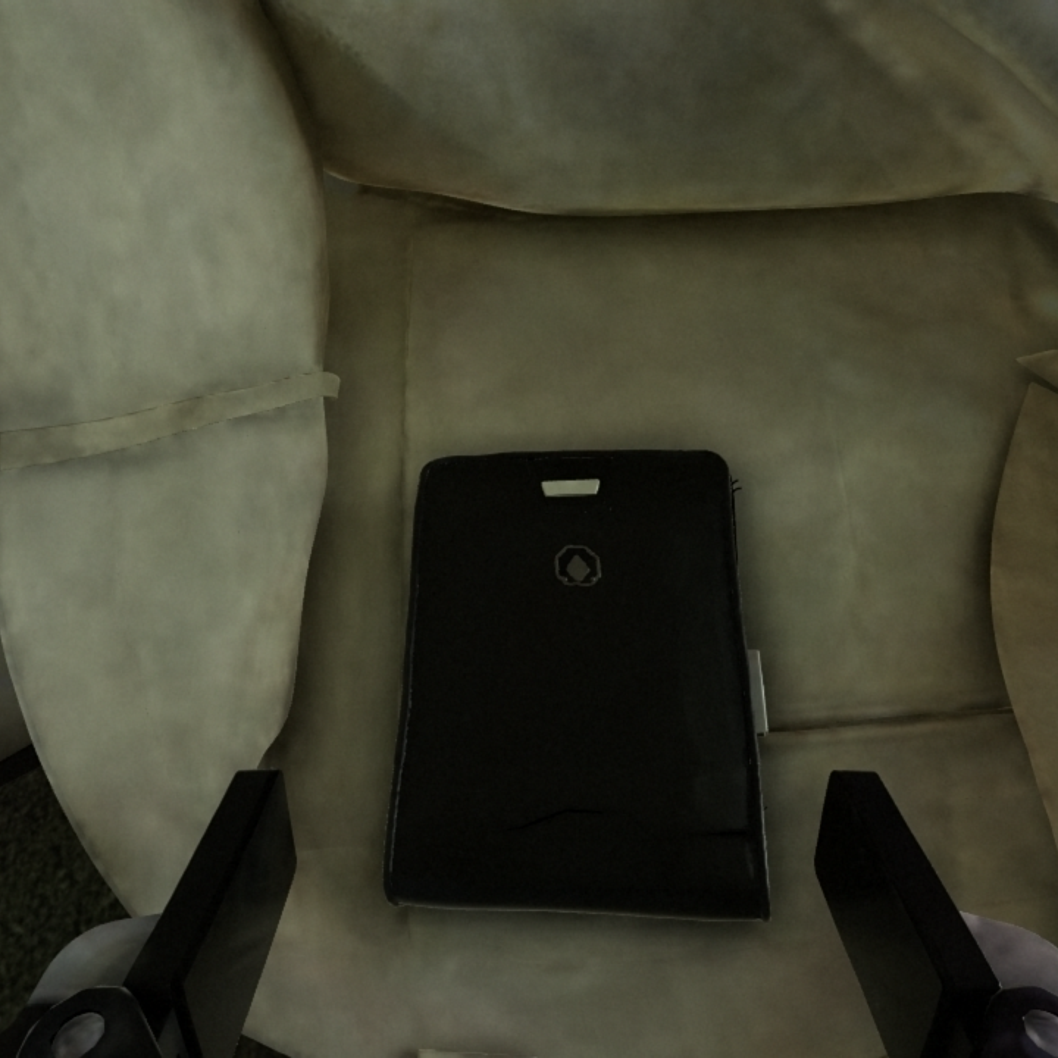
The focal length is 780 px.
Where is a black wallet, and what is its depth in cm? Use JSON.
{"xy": [563, 782], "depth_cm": 16.7}
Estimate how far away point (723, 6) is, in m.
0.207
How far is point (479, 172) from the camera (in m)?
0.241
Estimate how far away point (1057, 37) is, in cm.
14.5
